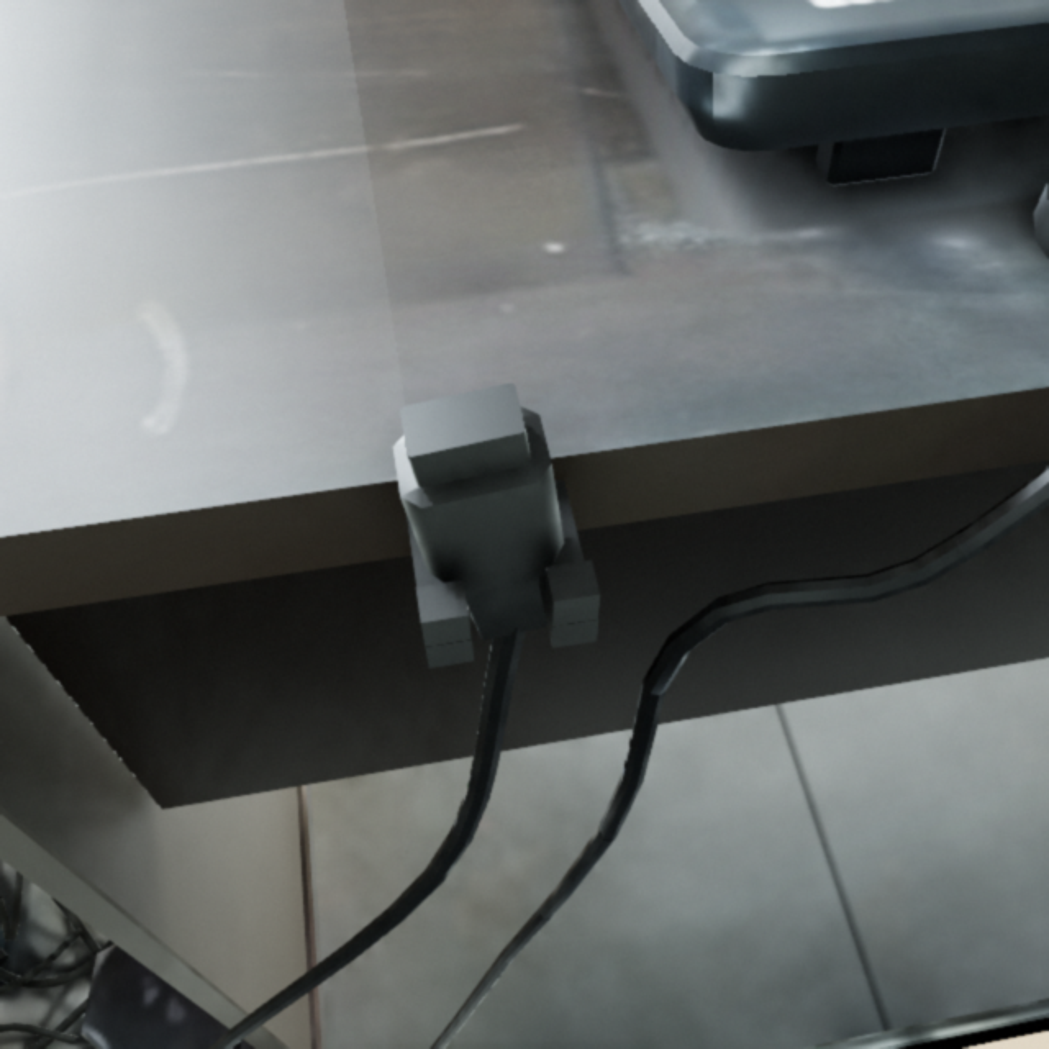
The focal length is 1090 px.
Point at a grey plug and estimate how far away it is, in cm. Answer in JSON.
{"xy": [456, 441], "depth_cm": 16.1}
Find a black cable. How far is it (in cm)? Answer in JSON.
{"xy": [472, 812], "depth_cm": 28.4}
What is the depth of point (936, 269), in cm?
22.6
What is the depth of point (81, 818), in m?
0.41
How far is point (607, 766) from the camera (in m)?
0.96
